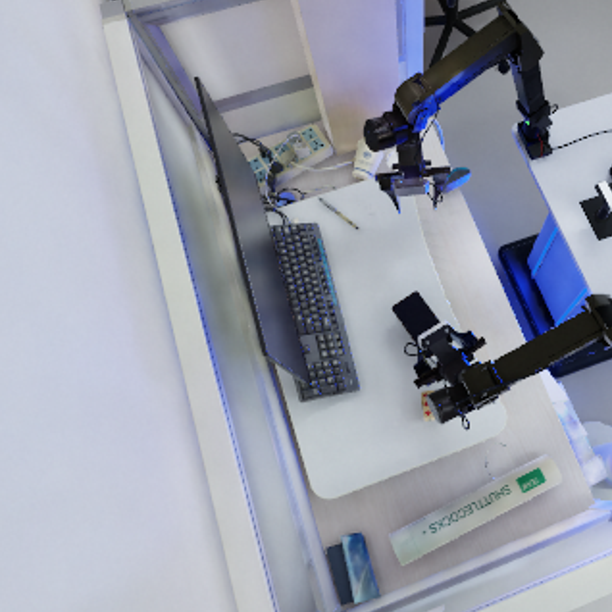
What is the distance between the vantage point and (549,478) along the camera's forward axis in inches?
38.84

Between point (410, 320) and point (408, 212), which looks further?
point (408, 212)

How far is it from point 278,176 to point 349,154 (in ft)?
0.66

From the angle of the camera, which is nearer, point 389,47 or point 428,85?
point 428,85

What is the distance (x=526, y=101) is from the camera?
1128mm

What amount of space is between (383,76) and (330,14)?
0.723 ft

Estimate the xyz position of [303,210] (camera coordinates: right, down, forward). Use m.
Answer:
(0.014, -0.238, 1.337)

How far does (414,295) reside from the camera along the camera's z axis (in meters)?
1.12

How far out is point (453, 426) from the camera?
3.531ft

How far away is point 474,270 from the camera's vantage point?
49.00 inches

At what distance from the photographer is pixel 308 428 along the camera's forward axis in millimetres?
1152

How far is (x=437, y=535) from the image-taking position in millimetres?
1005

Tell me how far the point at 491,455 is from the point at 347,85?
914mm

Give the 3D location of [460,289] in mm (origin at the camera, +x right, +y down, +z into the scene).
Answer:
(398, -42, 1236)

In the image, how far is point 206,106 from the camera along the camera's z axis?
38.87 inches

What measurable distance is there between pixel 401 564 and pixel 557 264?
1.06 metres

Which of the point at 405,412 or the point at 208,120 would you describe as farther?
the point at 405,412
